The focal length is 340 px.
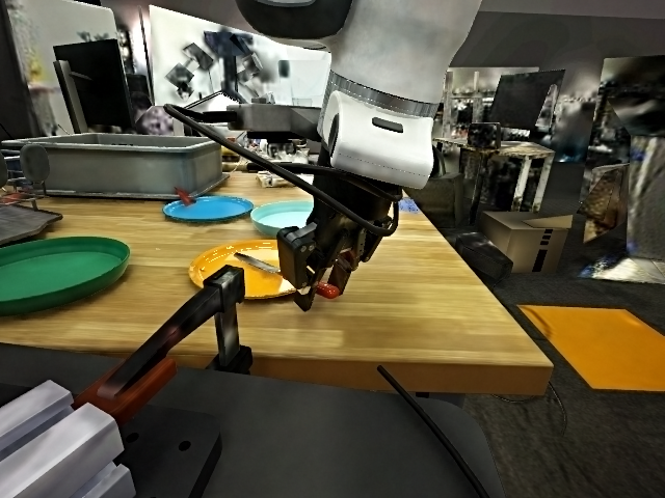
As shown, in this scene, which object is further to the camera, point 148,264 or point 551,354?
point 551,354

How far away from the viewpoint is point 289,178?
0.188 meters

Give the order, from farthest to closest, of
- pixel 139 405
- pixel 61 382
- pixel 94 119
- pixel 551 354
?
pixel 94 119 → pixel 551 354 → pixel 61 382 → pixel 139 405

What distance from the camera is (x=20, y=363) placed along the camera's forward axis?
0.716ft

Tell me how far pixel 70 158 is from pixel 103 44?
0.989 meters

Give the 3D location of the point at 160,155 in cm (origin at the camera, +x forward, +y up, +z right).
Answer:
(72.6, 20.0, -36.5)

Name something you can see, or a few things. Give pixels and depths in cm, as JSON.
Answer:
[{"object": "knife", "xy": [250, 259], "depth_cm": 47.5}, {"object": "green plate", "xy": [40, 272], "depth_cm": 43.1}, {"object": "dish rack", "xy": [25, 171], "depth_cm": 51.7}, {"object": "bright blue plate", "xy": [216, 205], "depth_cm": 74.3}]

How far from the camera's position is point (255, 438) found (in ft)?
0.574

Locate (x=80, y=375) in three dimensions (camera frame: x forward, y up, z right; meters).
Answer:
(0.211, -0.078, -0.156)

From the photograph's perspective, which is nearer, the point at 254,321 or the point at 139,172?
the point at 254,321

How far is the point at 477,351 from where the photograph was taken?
322mm

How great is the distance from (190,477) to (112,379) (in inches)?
2.10

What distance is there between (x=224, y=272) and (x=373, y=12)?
0.184 metres

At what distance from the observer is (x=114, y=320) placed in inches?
13.67

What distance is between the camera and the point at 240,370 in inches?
9.47

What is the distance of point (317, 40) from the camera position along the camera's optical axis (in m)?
0.236

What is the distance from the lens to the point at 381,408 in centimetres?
19.6

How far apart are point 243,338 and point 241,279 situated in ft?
0.417
